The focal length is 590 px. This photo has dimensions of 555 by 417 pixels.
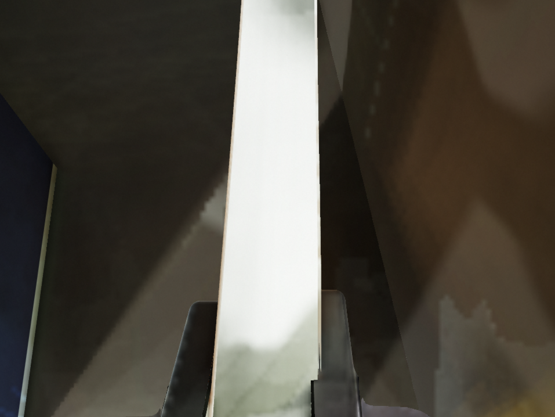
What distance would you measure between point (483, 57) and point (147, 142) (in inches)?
10.09

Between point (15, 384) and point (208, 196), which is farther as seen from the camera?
point (208, 196)

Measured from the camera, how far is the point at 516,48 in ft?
0.53

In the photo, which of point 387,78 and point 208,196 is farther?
point 208,196

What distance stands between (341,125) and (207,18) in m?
0.13

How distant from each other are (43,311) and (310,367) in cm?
29.9

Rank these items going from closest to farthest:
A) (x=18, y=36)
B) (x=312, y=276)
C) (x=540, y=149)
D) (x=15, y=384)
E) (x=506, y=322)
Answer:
1. (x=312, y=276)
2. (x=540, y=149)
3. (x=506, y=322)
4. (x=15, y=384)
5. (x=18, y=36)

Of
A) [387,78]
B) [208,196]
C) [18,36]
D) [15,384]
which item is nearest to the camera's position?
[387,78]

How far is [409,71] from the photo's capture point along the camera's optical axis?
25.6 centimetres

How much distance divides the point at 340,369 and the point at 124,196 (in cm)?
30.9

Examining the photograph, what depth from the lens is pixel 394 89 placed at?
0.926 ft

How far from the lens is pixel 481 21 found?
0.18 meters

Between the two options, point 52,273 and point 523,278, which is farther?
point 52,273

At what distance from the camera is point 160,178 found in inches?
15.02

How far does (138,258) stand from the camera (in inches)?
14.18

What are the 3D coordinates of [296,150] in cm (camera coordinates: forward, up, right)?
(10.7, 1.1, 0.3)

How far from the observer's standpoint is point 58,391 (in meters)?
0.33

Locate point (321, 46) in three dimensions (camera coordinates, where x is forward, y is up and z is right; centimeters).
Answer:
(42.3, 11.5, 3.1)

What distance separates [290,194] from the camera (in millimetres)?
102

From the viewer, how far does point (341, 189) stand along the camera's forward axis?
37.9cm

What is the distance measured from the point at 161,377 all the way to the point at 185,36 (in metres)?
0.24

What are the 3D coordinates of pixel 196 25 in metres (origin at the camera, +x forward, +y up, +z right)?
(0.429, 0.131, -0.058)

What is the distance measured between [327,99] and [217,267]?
140 millimetres
